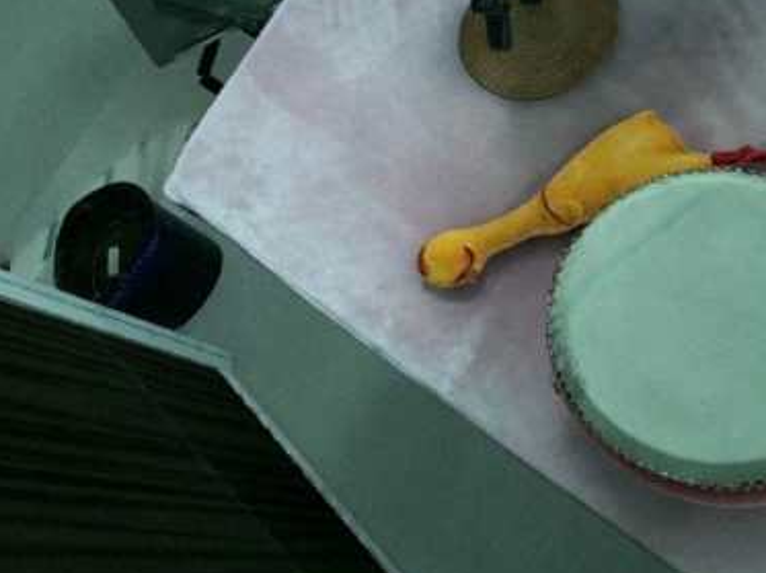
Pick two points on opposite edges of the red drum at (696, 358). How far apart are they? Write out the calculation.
Real span ≈ 21.8 cm
Edges: (696, 173), (696, 503)
Span in pixels = 503 − 173 = 330 px
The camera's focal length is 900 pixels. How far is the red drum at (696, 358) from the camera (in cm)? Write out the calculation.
Depth = focal length × real span / span in pixels = 900 × 21.8 / 330 = 59.5 cm
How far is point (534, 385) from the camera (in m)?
0.746
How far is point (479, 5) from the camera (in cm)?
75.4
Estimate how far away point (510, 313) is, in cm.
77.6
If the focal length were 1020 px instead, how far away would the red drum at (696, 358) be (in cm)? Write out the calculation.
Depth = focal length × real span / span in pixels = 1020 × 21.8 / 330 = 67.4 cm
